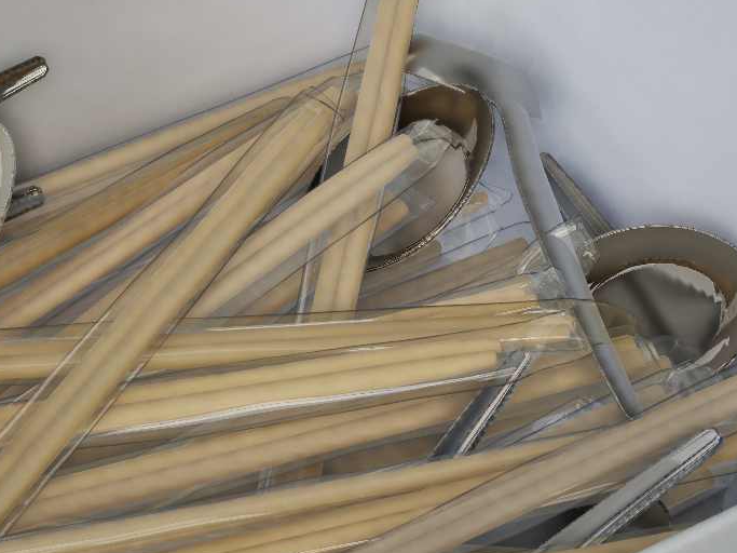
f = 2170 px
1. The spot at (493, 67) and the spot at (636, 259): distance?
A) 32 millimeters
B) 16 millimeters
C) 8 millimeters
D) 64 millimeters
D
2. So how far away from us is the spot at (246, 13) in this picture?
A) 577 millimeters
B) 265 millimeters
A
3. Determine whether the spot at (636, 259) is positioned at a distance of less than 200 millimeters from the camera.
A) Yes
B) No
B
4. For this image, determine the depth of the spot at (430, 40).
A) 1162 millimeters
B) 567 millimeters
B
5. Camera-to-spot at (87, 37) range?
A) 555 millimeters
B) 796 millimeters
A
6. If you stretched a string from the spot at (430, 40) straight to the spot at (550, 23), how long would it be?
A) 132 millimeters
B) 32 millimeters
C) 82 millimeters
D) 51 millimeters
B
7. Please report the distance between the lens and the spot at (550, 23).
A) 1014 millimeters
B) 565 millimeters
B
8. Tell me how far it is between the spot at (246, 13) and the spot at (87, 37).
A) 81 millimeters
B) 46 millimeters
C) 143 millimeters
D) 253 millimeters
B
